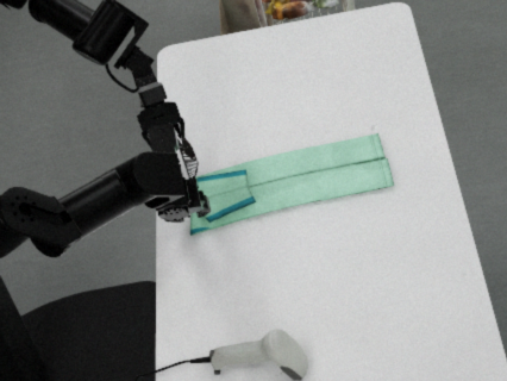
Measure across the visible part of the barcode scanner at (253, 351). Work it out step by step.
Real span ≈ 16.0 cm
Edge pixels: (214, 349), (307, 356)
Apparent span = √((307 − 214)² + (356 − 349)²) = 93 px
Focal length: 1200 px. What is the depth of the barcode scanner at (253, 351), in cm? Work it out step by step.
Depth = focal length × real span ÷ apparent span = 1200 × 16.0 ÷ 93 = 206.5 cm
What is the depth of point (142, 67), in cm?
234.3
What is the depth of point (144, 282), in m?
2.95
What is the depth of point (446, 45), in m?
3.88
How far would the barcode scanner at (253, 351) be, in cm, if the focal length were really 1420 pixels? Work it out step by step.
Depth = focal length × real span ÷ apparent span = 1420 × 16.0 ÷ 93 = 244.3 cm
